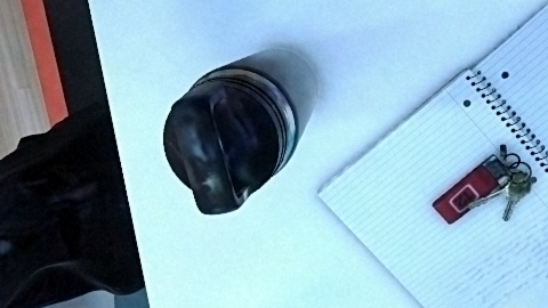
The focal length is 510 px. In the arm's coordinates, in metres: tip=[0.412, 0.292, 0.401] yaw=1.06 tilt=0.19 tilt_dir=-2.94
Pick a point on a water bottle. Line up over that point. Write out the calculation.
Water bottle: pixel (267, 71)
Where the gripper would land: (343, 79)
Offset right in the picture ≈ -0.048 m
Offset up in the picture ≈ 0.027 m
Picture right, in the arm's axes = (cos(yaw), sin(yaw)) = (cos(1.06), sin(1.06)) = (0.489, 0.872)
Picture up, in the arm's axes = (-sin(yaw), cos(yaw)) = (-0.872, 0.489)
Move = offset right × picture right + offset up × picture up = -0.048 × (0.489, 0.872) + 0.027 × (-0.872, 0.489) = (-0.047, -0.029) m
Goal = tip + move = (0.412, 0.292) + (-0.047, -0.029) = (0.365, 0.263) m
Length of the move = √((-0.047)² + (-0.029)²) = 0.055 m
Lined up to begin with (within 0.02 m)? 0.055 ≥ 0.02, so no
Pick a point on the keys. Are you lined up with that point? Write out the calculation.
Keys: pixel (482, 179)
Where the gripper would land: (343, 79)
Offset right in the picture ≈ 0.145 m
Offset up in the picture ≈ -0.097 m
Picture right, in the arm's axes = (cos(yaw), sin(yaw)) = (cos(1.06), sin(1.06)) = (0.489, 0.872)
Picture up, in the arm's axes = (-sin(yaw), cos(yaw)) = (-0.872, 0.489)
Move = offset right × picture right + offset up × picture up = 0.145 × (0.489, 0.872) + (-0.097) × (-0.872, 0.489) = (0.155, 0.079) m
Goal = tip + move = (0.412, 0.292) + (0.155, 0.079) = (0.567, 0.371) m
Length of the move = √(0.155² + 0.079²) = 0.174 m
Lined up (within 0.02 m)? 0.174 ≥ 0.02, so no
